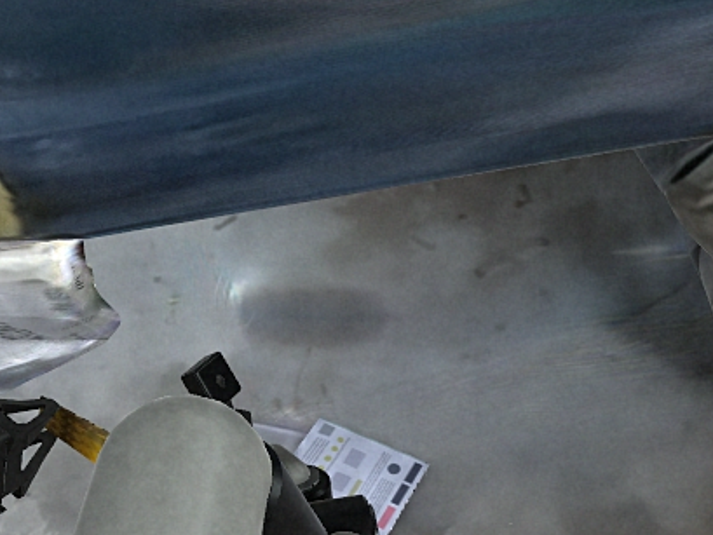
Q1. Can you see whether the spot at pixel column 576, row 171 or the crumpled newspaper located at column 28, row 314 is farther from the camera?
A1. the spot at pixel column 576, row 171

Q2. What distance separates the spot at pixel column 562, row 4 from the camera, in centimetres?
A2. 73.6 cm

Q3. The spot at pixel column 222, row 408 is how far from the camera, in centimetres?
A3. 56.6 cm

